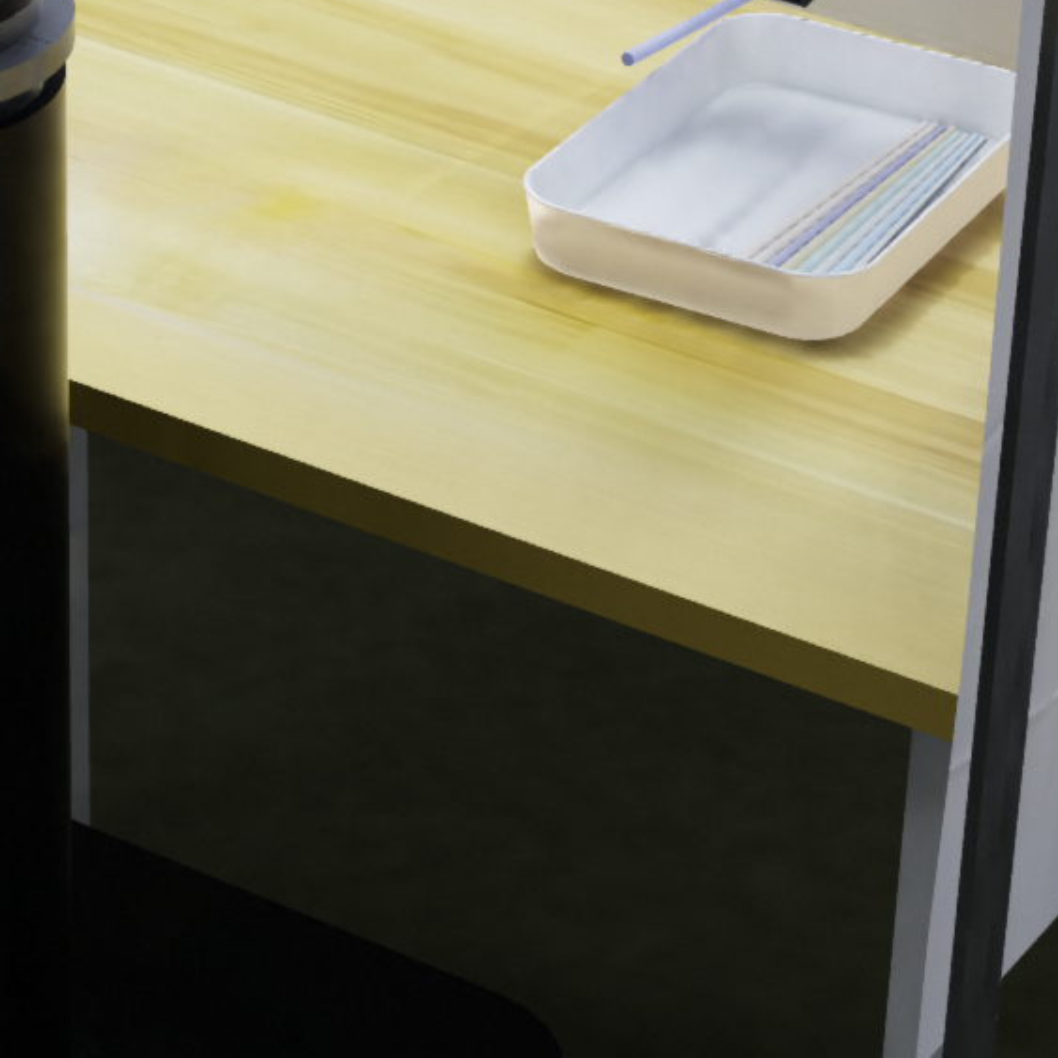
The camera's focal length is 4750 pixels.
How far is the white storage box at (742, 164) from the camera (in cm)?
248.9
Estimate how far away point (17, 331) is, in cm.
209.9
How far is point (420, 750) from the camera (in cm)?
339.5
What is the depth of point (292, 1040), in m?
2.422
